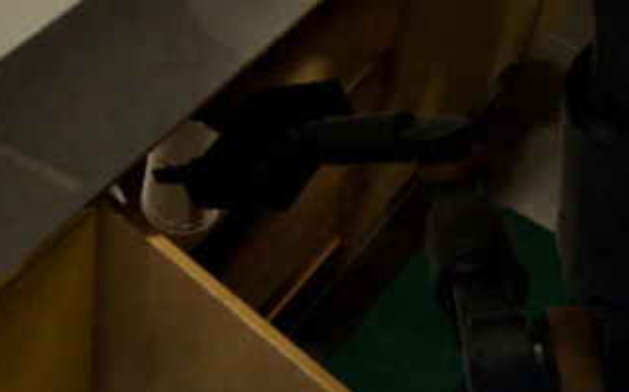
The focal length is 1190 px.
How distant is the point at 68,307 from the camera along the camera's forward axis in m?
0.943

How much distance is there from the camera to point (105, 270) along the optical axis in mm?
955

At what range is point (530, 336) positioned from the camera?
67.5 cm

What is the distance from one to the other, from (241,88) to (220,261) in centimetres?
21.3

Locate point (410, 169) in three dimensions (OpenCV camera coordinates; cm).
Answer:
(14.0, -3.9, 175.3)

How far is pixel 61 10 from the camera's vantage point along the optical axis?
2.249 ft

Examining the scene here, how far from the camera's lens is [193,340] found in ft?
2.998

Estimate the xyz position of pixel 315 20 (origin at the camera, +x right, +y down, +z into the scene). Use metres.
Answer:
(0.001, -0.213, 1.435)

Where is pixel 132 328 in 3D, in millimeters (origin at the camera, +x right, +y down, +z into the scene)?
(-149, 109, 976)

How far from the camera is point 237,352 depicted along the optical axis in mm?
875

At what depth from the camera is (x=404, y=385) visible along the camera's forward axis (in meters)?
1.290

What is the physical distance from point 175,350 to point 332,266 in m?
0.745

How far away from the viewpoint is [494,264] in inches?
30.77

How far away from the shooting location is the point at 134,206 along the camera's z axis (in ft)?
3.952

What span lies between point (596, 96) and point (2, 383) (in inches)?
22.85
